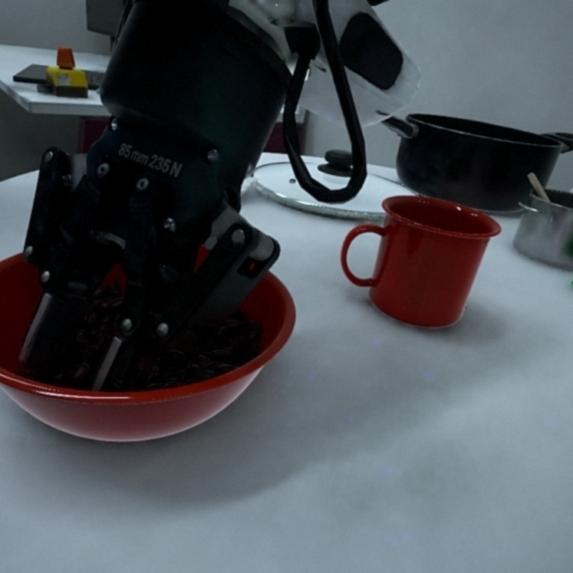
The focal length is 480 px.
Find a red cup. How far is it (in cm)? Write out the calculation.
Position in the image: (446, 239)
Endpoints: (354, 227), (473, 282)
Apparent size = √((473 − 354)² + (282 − 227)²) = 131 px
Actual size ≈ 10.0 cm
Depth = focal length × actual size / apparent size = 480 × 10.0 / 131 = 36.6 cm
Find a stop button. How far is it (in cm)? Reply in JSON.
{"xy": [66, 87], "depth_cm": 112.4}
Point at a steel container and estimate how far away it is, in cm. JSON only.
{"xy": [554, 224], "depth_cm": 52.6}
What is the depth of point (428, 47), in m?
1.132
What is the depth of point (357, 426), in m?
0.264
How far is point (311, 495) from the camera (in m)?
0.219
